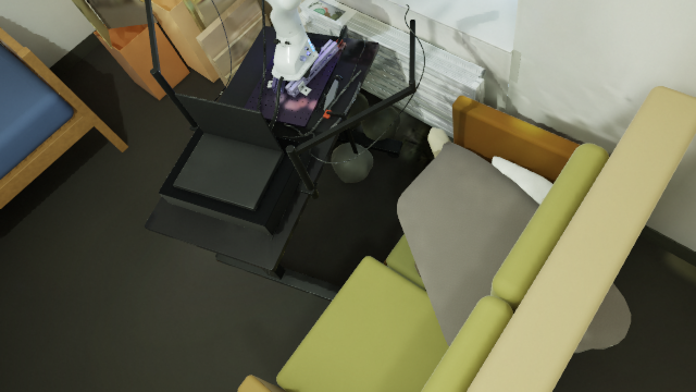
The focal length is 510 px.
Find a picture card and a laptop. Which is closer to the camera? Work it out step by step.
Picture card: pixel (337, 13), depth ≈ 251.7 cm
Laptop: pixel (220, 158), depth ≈ 191.9 cm
Comparison: 191.9 < 251.7
Closer to the camera: laptop
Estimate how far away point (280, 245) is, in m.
1.817
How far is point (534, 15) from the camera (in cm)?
178.2
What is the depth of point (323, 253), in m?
2.595
